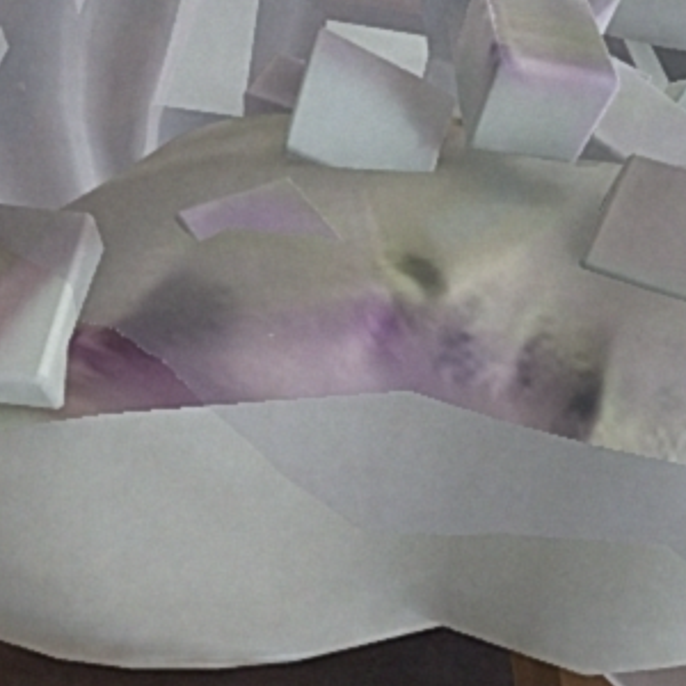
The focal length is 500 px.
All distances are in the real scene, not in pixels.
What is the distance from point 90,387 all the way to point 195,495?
0.074 feet

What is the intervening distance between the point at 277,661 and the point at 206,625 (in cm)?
2.1

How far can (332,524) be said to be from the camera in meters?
0.09

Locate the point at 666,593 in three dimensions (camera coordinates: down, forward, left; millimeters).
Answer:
(42, 77, -53)

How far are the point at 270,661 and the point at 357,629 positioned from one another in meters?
0.02

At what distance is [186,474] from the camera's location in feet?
0.25

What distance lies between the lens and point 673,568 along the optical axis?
0.251 feet

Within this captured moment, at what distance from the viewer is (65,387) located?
2.89 inches

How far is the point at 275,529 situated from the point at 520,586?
0.146ft

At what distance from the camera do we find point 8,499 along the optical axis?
0.230 ft

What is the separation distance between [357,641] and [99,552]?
5.6cm

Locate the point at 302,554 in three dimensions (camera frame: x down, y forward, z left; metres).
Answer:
(0.039, 0.085, 0.007)

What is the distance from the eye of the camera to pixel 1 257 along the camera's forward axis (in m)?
0.08

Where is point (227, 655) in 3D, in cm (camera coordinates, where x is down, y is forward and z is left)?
(6.0, 8.5, 2.2)

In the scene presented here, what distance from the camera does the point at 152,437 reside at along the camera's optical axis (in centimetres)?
7.6

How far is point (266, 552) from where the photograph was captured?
8.3cm

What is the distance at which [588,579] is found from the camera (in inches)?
3.11
